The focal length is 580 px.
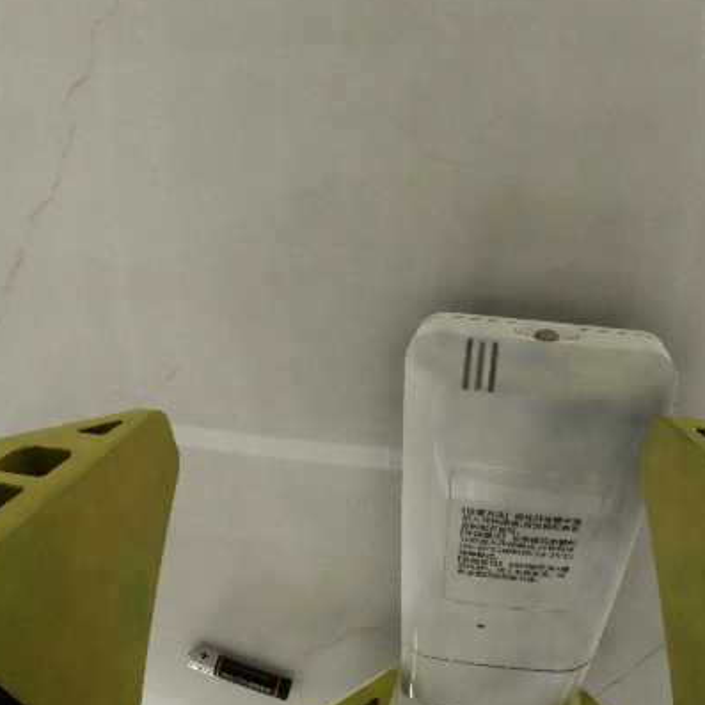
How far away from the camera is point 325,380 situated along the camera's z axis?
0.496 feet

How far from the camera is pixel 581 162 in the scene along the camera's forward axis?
11.5 cm

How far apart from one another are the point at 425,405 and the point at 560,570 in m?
0.051

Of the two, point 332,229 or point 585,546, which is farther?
point 332,229

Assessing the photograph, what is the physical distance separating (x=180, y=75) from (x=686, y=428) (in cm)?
13.1

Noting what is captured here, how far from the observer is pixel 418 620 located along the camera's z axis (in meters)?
0.138

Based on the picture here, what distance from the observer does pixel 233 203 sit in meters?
0.136

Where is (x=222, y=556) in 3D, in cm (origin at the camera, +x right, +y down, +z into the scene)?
(-4.6, 7.0, 18.9)

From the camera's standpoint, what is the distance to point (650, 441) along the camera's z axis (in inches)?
3.52

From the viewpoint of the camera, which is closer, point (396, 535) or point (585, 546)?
point (585, 546)

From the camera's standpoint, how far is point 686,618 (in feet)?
0.233

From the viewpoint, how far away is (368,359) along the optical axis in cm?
14.6

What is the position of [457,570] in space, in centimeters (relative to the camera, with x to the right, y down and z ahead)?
(2.3, 5.1, 12.6)

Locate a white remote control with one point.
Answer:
(524, 398)

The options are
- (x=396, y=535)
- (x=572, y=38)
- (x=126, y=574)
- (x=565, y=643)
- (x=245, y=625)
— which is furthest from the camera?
(x=245, y=625)

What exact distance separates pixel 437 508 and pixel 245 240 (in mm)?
78

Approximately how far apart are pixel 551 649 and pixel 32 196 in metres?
0.188

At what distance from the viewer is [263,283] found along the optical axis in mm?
143
